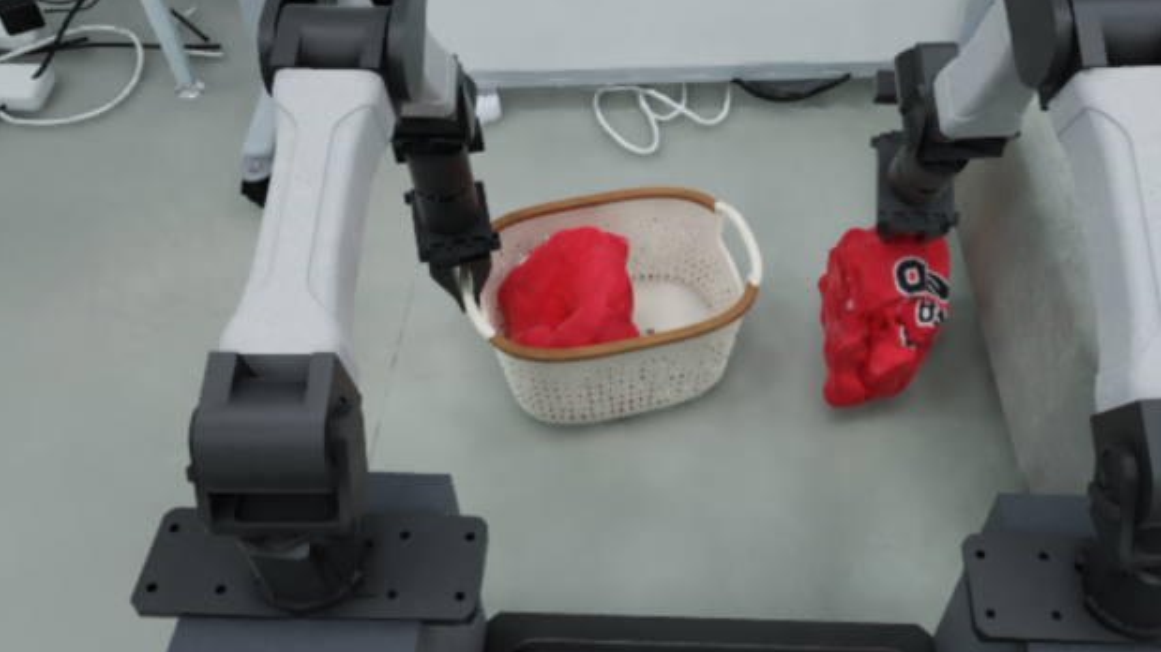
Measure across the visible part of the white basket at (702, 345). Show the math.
True span ≈ 30.0 cm
Edge pixels: (478, 330), (761, 274)
Span in pixels = sqrt((761 - 478)^2 + (330 - 274)^2) = 288 px
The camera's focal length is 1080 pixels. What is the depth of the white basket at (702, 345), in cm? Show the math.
Distance from the camera = focal length * true span / span in pixels = 1080 * 30.0 / 288 = 112.5 cm
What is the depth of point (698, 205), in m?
1.243
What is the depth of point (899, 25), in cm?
151.7
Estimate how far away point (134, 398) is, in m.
1.199
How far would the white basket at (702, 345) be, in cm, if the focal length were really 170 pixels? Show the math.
Distance from the camera = focal length * true span / span in pixels = 170 * 30.0 / 288 = 17.7 cm
